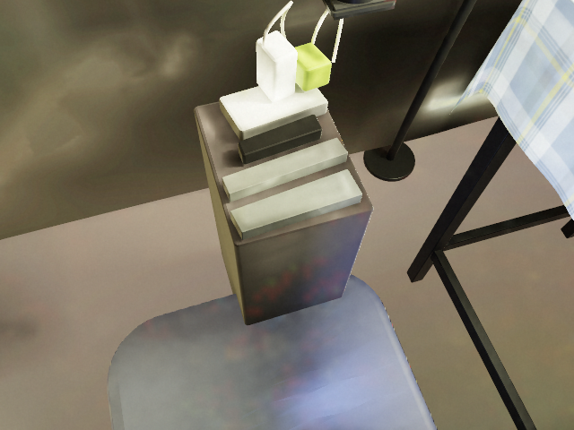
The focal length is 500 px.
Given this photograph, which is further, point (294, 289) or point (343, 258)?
point (294, 289)

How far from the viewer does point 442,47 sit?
1030 mm

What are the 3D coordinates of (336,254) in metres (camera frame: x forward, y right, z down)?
(0.729, 0.072, 0.058)

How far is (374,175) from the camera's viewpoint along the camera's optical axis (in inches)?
52.09

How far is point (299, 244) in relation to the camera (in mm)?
656

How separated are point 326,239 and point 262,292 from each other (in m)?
0.16

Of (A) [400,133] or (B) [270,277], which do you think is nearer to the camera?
(B) [270,277]

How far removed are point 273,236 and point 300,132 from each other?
15.0 centimetres

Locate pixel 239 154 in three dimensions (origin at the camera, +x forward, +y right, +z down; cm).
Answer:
(66.5, -6.3, -8.0)

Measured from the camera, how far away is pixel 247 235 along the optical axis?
602 mm

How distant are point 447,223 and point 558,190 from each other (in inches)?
13.11

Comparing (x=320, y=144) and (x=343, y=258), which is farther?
(x=343, y=258)

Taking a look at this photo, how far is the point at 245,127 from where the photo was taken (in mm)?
664

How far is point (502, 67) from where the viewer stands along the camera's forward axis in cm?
60.5

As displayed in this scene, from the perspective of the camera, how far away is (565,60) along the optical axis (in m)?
0.51

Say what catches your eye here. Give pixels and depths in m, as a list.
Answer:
- black power brick (256, 152): 0.651 m
- grey-green bar (239, 188): 0.622 m

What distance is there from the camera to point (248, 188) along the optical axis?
2.055 feet

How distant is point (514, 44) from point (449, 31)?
46.2cm
